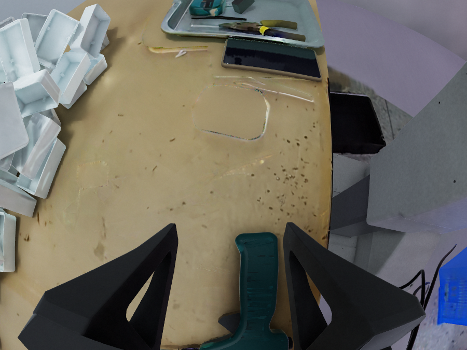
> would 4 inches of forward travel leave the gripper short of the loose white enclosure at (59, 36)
yes
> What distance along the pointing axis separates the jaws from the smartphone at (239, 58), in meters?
0.280 meters
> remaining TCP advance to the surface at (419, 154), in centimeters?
18.4 centimeters
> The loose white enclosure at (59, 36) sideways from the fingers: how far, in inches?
11.4 inches to the left
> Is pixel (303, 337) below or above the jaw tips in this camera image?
below
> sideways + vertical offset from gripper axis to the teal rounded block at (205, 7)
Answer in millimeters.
58 millimeters to the left / 196 millimeters up
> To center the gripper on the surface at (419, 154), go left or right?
right
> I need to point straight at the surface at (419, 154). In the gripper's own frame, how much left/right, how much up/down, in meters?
0.314 meters to the right / 0.034 meters down
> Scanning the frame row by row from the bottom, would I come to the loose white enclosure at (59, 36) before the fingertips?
no
